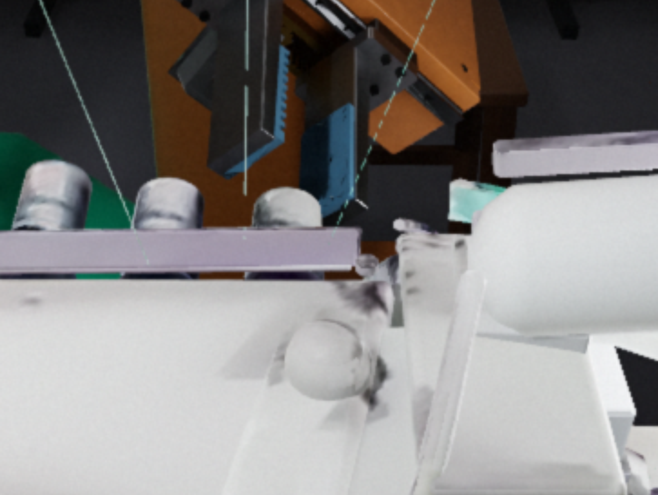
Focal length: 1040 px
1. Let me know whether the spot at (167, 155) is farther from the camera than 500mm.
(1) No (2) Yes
2
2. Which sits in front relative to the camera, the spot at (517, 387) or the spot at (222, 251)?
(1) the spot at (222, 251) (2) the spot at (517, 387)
2
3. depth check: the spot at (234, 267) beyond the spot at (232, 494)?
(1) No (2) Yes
2
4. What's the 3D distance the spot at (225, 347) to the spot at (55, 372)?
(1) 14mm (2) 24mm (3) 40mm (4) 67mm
3
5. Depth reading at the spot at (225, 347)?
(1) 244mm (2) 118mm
1
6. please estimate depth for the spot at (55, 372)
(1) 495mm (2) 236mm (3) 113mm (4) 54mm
2
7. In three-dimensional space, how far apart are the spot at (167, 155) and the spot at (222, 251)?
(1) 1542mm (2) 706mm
2
